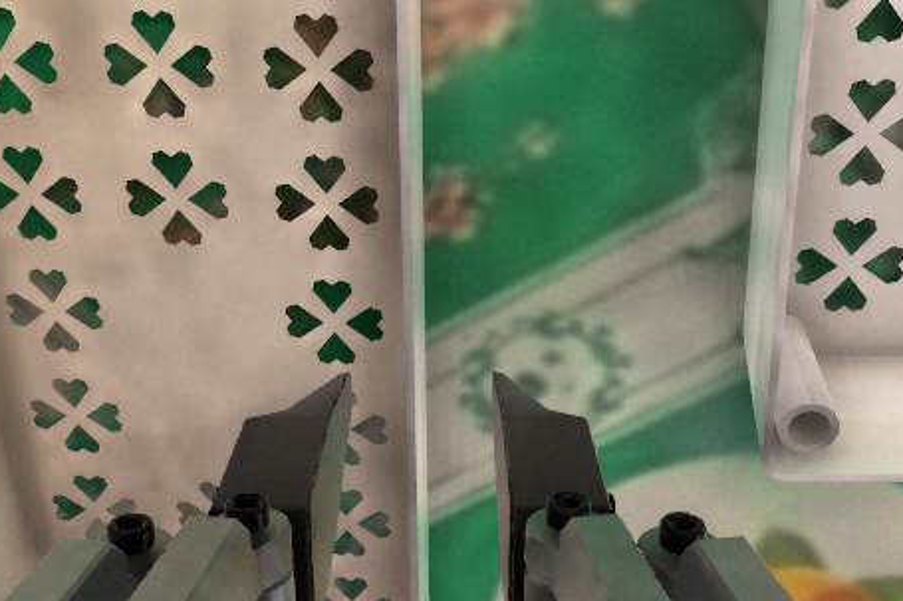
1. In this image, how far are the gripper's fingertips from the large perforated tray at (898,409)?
roughly 0.088 m
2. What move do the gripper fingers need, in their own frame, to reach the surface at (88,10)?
left 0.059 m, then up 0.063 m, then forward 0.023 m
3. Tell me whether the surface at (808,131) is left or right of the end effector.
right
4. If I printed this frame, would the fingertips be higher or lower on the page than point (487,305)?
lower
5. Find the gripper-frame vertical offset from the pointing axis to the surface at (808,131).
up 0.042 m
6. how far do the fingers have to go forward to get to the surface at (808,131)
roughly 0.016 m
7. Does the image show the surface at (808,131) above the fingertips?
yes
